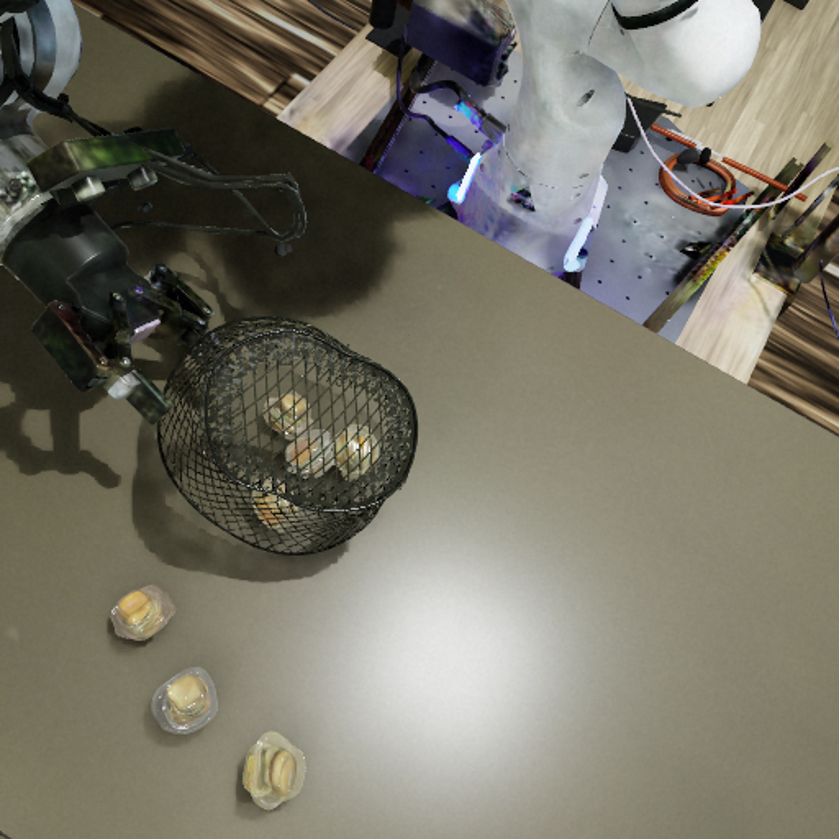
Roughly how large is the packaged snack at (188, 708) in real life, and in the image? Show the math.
Actual span ≈ 4.2 cm
Edges: (172, 676), (198, 729)
Span in the image = sqrt((198 - 172)^2 + (729 - 676)^2) = 59 px
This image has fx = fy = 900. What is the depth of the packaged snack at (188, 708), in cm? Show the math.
Distance from the camera = focal length * actual span / span in the image = 900 * 4.2 / 59 = 64.1 cm
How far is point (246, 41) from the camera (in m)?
2.218
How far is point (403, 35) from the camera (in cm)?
125.0
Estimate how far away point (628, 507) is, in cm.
79.1
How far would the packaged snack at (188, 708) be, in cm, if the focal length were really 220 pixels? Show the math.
Distance from the camera = focal length * actual span / span in the image = 220 * 4.2 / 59 = 15.7 cm
